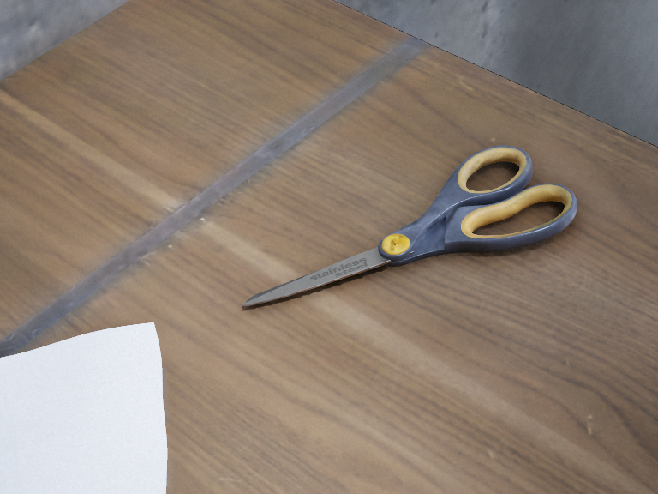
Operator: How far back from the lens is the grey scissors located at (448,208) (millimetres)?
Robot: It's 919 millimetres away.
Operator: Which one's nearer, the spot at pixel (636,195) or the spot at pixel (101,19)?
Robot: Going with the spot at pixel (636,195).
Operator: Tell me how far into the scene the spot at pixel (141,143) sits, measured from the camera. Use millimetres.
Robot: Its depth is about 1026 millimetres.
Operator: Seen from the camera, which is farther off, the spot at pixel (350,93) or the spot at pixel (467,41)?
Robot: The spot at pixel (467,41) is further away.
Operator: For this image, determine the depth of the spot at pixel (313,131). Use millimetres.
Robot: It's roughly 1010 millimetres from the lens.
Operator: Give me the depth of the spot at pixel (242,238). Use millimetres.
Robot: About 943 millimetres from the camera.
